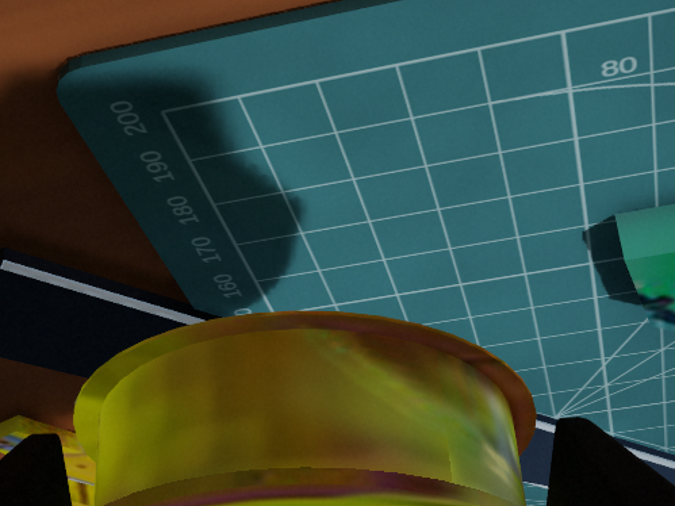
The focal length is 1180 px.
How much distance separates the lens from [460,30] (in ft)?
0.46

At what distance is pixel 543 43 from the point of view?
0.14 meters

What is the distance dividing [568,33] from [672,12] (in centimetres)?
1.2

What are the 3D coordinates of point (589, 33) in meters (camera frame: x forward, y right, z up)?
(0.140, 0.030, 0.026)

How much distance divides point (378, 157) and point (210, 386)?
2.32 inches

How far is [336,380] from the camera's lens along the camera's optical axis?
0.344ft

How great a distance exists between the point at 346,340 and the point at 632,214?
7.5cm

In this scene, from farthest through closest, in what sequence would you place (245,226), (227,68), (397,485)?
(245,226)
(227,68)
(397,485)

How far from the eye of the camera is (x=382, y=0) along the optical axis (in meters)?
0.14

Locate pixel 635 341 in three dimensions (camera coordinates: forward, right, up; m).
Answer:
(0.199, 0.050, -0.015)

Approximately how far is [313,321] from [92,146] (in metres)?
0.06

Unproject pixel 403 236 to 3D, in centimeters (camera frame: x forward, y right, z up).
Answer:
(17.2, 1.0, 0.2)

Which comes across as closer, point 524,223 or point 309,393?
point 309,393

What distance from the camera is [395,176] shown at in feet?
0.53

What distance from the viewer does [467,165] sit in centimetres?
15.9

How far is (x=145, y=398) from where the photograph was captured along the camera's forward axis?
0.362 feet

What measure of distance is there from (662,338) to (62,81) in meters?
0.11

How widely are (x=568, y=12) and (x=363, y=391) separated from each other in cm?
5.7

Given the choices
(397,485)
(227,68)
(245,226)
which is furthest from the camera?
(245,226)

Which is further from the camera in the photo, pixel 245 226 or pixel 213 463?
pixel 245 226

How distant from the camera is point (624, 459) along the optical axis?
0.10 m

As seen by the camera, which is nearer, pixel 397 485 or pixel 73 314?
pixel 397 485

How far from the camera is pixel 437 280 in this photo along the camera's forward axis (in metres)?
0.18
